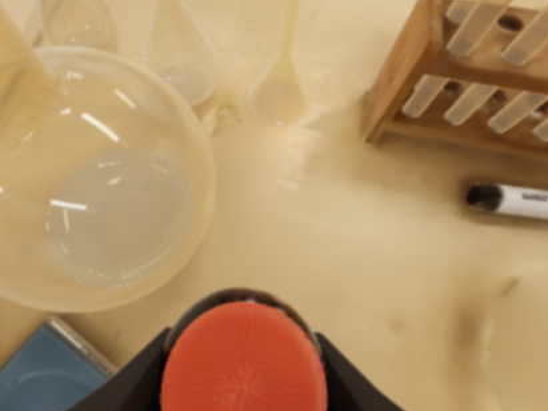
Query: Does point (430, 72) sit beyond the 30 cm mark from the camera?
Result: no
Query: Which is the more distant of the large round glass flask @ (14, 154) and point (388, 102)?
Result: point (388, 102)
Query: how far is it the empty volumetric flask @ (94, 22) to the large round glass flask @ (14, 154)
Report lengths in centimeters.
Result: 18.5
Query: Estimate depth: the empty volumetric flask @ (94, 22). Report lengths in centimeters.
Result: 21.8
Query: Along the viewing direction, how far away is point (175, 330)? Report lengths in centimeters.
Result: 8.3
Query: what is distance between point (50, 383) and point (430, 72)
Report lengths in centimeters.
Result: 25.8
